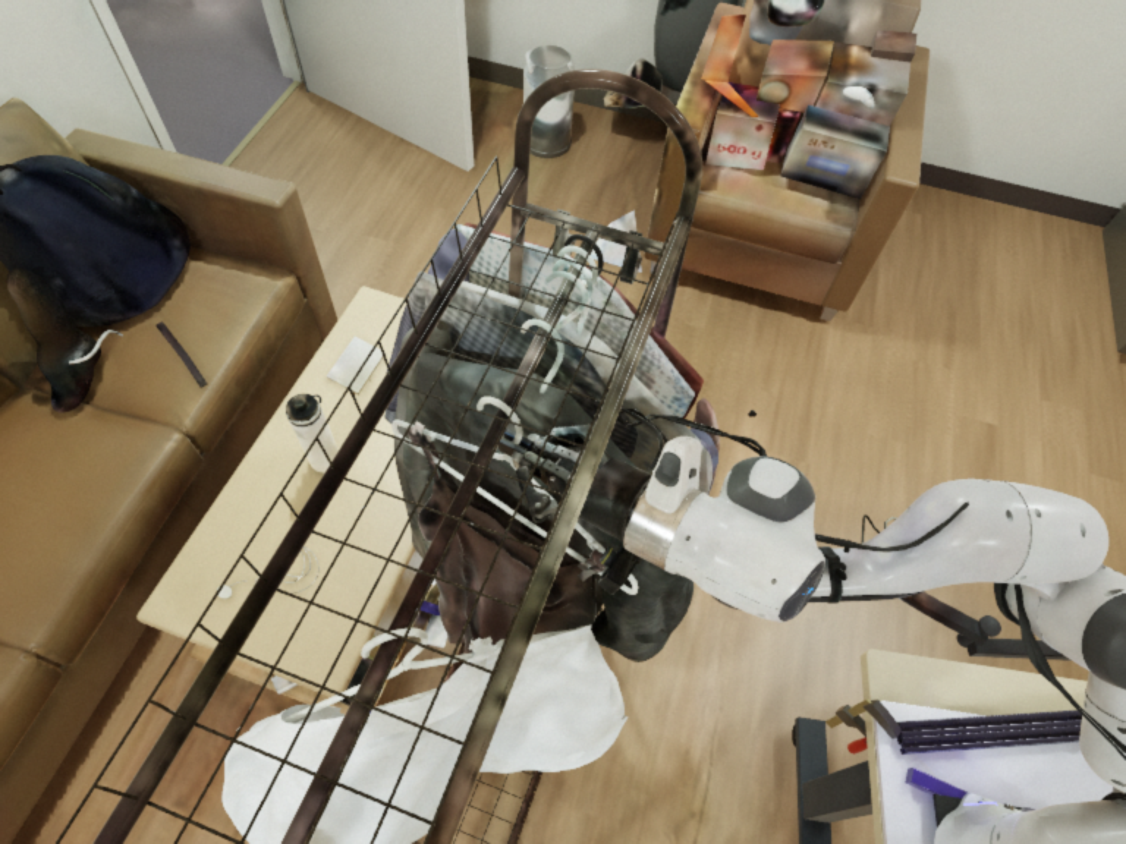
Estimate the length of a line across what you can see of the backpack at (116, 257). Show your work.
True size ≈ 50.0 cm
Endpoints: (11, 297), (187, 232)
Size in the image = √((187 − 11)² + (297 − 232)²) = 188 px
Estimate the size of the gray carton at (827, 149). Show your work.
True size ≈ 28.0 cm
Endpoints: (792, 139), (879, 164)
Size in the image = √((879 − 792)² + (164 − 139)²) = 91 px
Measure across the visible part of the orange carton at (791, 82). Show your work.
True size ≈ 22.8 cm
Endpoints: (785, 108), (802, 41)
Size in the image = √((802 − 785)² + (108 − 41)²) = 69 px
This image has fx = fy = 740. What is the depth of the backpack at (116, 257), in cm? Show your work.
Depth = focal length × true size ÷ size in the image = 740 × 50.0 ÷ 188 = 196.8 cm
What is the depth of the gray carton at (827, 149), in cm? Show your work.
Depth = focal length × true size ÷ size in the image = 740 × 28.0 ÷ 91 = 227.7 cm
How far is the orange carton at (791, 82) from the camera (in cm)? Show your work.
Depth = focal length × true size ÷ size in the image = 740 × 22.8 ÷ 69 = 244.5 cm
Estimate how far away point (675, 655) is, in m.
2.091
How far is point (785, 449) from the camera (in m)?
2.476
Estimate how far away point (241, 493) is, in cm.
179.2
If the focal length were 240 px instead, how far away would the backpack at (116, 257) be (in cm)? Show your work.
Depth = focal length × true size ÷ size in the image = 240 × 50.0 ÷ 188 = 63.8 cm
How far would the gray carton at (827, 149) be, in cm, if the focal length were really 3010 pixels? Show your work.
Depth = focal length × true size ÷ size in the image = 3010 × 28.0 ÷ 91 = 926.2 cm
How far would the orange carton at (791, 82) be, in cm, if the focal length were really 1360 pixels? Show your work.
Depth = focal length × true size ÷ size in the image = 1360 × 22.8 ÷ 69 = 449.4 cm
